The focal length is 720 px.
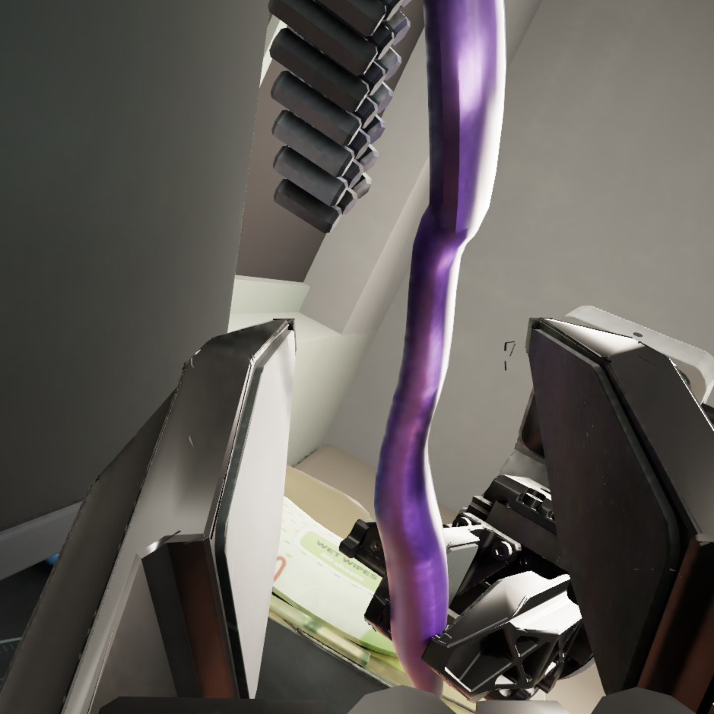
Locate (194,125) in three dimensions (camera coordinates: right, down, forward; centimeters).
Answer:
(-8.2, -11.7, 36.4)

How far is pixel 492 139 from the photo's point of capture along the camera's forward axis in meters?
0.068

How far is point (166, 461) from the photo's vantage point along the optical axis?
0.064 metres

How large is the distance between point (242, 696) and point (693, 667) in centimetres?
4.2

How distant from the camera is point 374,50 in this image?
6.4cm

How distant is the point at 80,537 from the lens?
0.066 meters

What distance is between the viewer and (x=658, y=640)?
2.53 inches

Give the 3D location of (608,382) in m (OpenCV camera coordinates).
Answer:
(0.026, 0.003, 0.075)

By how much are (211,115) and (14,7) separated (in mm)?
149

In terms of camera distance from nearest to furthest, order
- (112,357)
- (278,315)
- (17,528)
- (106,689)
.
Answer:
1. (106,689)
2. (17,528)
3. (112,357)
4. (278,315)

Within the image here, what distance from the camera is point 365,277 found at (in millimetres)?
2000

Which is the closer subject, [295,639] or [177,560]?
[177,560]

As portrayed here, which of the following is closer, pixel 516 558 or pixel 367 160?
pixel 367 160

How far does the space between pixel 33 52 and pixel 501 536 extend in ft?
0.735

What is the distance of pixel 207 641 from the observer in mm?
65

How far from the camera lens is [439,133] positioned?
2.57 inches

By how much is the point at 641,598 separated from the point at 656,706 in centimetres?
3.8
